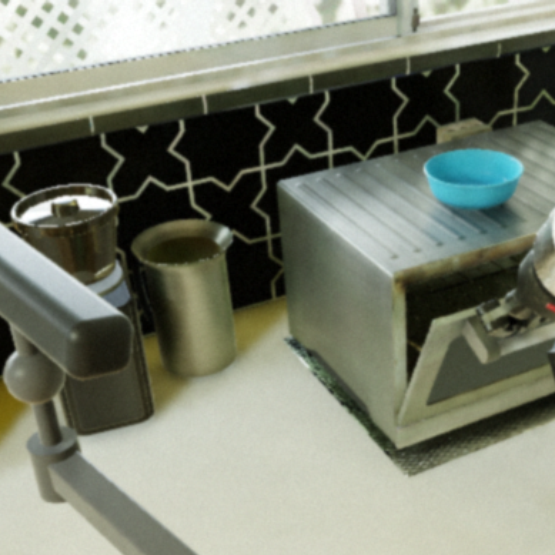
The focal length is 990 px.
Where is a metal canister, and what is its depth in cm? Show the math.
Pixel: (200, 307)
Edge pixels: (180, 220), (186, 377)
Size in the image = sqrt((186 - 180)^2 + (377 - 220)^2) = 157 px
Real size ≈ 21.3 cm
Depth = focal length * real size / size in the image = 990 * 21.3 / 157 = 134.3 cm
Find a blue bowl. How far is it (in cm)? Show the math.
Pixel: (478, 181)
Edge pixels: (428, 179), (519, 179)
Size in the image = 519 - 428 = 91 px
Real size ≈ 10.5 cm
Depth = focal length * real size / size in the image = 990 * 10.5 / 91 = 114.2 cm
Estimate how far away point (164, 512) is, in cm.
110.5
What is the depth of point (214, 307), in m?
1.289
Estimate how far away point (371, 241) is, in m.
1.091
